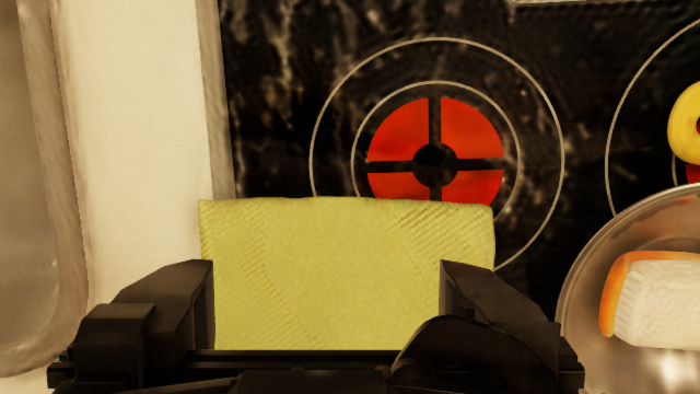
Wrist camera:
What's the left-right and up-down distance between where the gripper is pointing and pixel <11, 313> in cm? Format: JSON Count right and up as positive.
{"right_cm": -14, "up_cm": -5}
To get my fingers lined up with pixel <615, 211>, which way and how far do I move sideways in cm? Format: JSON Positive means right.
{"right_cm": 10}
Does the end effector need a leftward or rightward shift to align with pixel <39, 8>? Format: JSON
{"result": "left"}
